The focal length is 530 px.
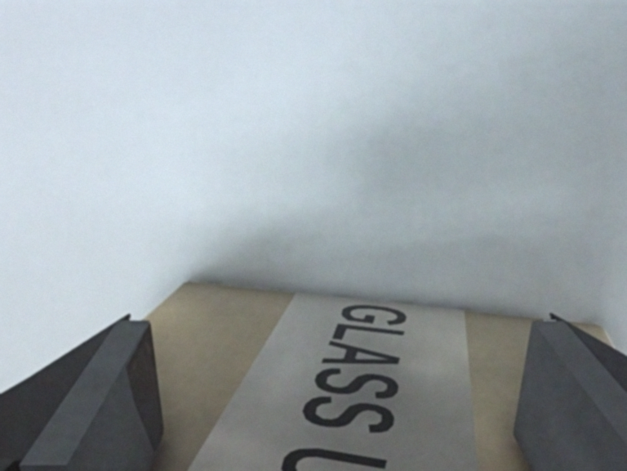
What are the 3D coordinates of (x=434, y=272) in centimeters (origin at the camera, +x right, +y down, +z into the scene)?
(3.8, 1.2, 16.5)

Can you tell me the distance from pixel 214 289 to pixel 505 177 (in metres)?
0.100

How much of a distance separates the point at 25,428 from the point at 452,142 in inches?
4.85

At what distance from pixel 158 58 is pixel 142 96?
13 mm

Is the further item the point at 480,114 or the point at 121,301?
the point at 121,301

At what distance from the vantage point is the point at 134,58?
163mm

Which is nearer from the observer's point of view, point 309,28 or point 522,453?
point 522,453

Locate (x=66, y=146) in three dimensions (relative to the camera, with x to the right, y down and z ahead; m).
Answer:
(-0.084, -0.030, 0.180)

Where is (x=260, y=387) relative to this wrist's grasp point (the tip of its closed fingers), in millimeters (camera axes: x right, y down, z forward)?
(-18, 11, 13)

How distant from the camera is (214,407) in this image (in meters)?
0.119

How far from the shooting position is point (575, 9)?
132 mm

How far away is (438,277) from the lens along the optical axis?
0.543 feet

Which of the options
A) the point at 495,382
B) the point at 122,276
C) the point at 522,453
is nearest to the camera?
the point at 522,453

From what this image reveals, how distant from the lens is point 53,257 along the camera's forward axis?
0.648 feet

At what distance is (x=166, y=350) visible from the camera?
0.469 ft

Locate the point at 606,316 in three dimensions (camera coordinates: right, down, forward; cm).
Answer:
(8.8, 2.4, 15.8)

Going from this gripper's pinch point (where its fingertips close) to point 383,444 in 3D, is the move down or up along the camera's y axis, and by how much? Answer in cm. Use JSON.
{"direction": "down", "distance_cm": 1.7}

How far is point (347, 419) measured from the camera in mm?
115

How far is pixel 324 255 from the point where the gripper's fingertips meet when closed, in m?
0.062

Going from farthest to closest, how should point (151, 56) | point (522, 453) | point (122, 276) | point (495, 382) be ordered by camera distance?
point (122, 276), point (151, 56), point (495, 382), point (522, 453)

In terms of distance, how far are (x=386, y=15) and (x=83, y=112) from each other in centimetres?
10.2

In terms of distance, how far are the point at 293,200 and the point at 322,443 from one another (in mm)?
81

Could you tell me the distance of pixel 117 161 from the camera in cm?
17.7

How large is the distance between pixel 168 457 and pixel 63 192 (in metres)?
0.117

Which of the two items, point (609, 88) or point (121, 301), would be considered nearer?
point (609, 88)

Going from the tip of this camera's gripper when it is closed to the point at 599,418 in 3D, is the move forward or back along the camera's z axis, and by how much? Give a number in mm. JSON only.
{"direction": "back", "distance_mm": 37}

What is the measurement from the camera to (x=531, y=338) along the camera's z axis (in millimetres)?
100
